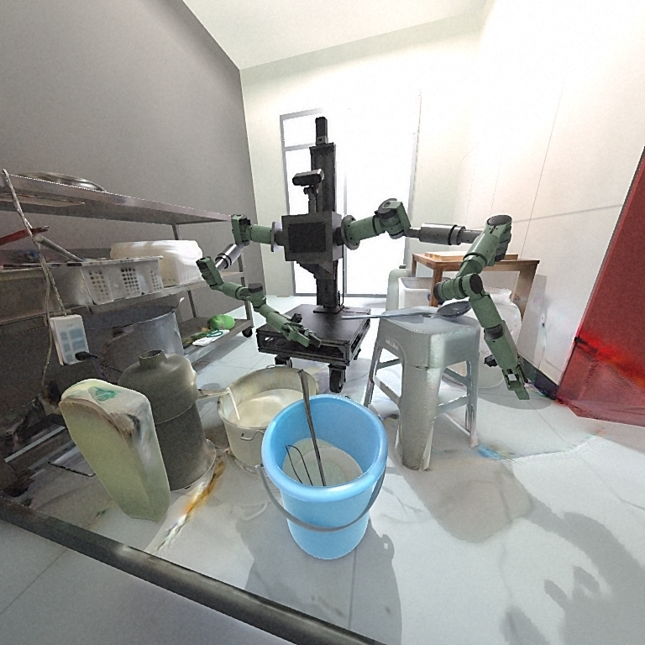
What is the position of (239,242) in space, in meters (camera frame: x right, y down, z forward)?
(-0.458, -0.444, 1.234)

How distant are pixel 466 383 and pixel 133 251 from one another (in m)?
1.78

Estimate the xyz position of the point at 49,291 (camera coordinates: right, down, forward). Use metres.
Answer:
(-0.930, -0.104, 0.758)

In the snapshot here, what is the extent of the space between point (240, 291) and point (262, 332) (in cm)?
34.8

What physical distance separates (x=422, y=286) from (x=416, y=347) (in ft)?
5.81

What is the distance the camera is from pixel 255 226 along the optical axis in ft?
3.97

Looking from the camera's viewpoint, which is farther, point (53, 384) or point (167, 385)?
point (53, 384)

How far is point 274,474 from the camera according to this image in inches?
19.91

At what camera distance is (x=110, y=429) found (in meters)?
0.56

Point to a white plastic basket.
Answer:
(71, 279)

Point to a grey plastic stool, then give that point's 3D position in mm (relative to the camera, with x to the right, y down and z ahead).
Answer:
[424, 334], at (331, 40, 723)

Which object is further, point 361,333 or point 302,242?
point 361,333

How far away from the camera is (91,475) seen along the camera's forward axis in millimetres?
831

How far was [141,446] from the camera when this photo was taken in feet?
1.92

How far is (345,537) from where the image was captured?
0.56m

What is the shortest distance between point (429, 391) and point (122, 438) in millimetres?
889

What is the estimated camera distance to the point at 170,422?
716mm

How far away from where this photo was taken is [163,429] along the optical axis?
0.71 meters

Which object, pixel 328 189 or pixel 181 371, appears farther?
pixel 328 189
